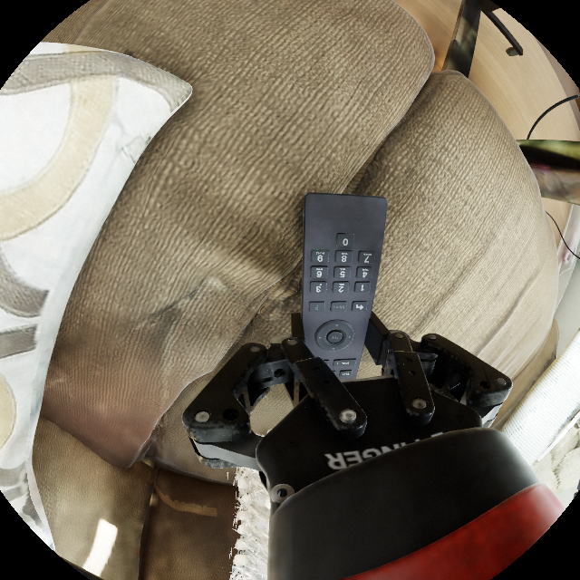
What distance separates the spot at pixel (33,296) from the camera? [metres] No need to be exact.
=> Approximately 0.07m.
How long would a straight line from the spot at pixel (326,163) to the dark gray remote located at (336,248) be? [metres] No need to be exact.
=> Approximately 0.05m.
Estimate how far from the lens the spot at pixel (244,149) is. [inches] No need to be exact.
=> Approximately 5in.
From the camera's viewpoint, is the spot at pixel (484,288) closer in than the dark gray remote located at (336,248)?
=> Nope.
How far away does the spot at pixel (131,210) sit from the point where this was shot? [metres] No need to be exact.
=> Approximately 0.12m.
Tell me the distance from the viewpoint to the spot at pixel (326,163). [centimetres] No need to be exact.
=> Approximately 13cm.
